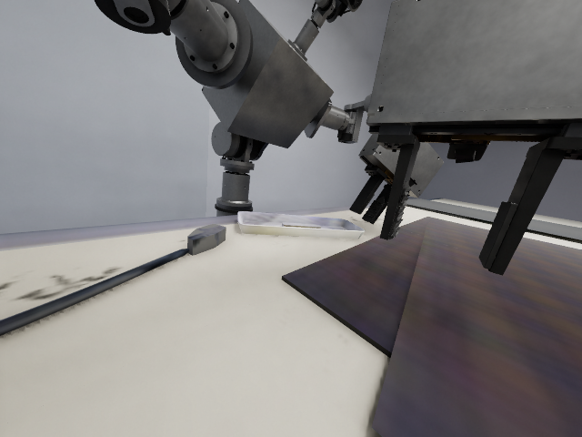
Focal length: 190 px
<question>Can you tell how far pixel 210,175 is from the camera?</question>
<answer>approx. 1.287 m</answer>
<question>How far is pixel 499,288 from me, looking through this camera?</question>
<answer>approx. 0.229 m</answer>
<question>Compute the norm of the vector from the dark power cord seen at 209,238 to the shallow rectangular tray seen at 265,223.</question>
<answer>approx. 0.142 m</answer>
